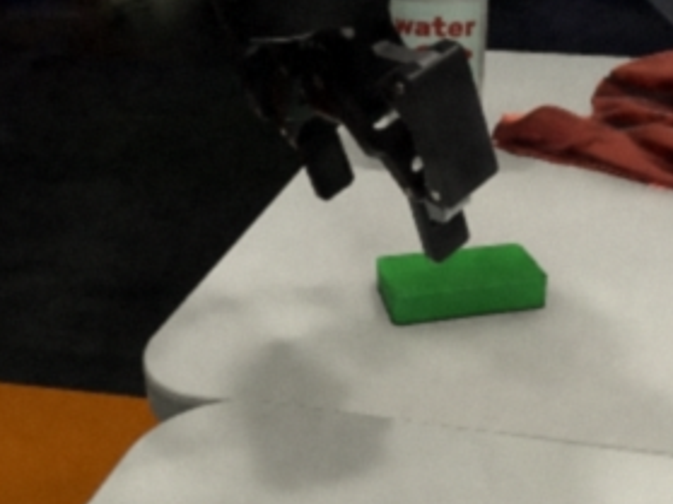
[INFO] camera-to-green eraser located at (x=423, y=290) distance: 0.489 m
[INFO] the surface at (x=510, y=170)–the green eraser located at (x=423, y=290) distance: 0.284 m
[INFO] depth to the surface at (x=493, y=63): 1.124 m
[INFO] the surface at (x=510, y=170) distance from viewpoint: 0.731 m
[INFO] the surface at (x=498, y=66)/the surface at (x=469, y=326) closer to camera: the surface at (x=469, y=326)
